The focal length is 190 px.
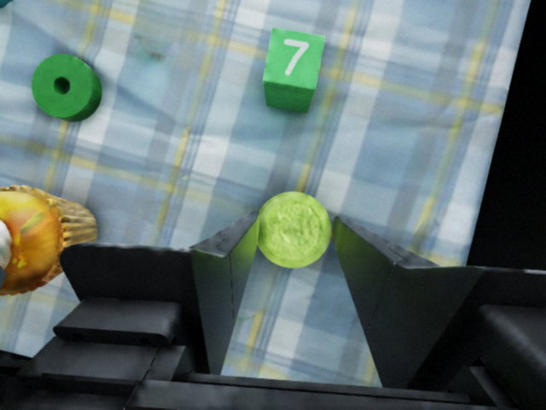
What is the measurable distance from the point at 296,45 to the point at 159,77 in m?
0.100

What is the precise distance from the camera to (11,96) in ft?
0.469

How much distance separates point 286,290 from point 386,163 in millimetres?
115

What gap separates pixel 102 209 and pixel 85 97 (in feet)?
0.256

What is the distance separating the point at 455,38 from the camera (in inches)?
5.24

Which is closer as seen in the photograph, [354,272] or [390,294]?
[390,294]

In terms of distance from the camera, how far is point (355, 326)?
13.9cm

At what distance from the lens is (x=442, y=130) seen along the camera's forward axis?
5.29 inches

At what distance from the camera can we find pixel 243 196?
13.9 cm

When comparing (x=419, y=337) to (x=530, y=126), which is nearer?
(x=419, y=337)

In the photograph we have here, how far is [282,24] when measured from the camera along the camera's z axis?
136mm

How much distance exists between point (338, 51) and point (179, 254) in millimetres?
165

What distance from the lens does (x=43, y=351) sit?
1.56 inches

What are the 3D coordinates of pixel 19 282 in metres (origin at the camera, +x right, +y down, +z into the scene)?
(-0.137, 0.042, 0.105)

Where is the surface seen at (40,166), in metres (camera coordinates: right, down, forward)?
(-0.172, -0.029, 0.143)

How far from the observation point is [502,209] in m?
0.434

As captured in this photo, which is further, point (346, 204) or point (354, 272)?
point (346, 204)
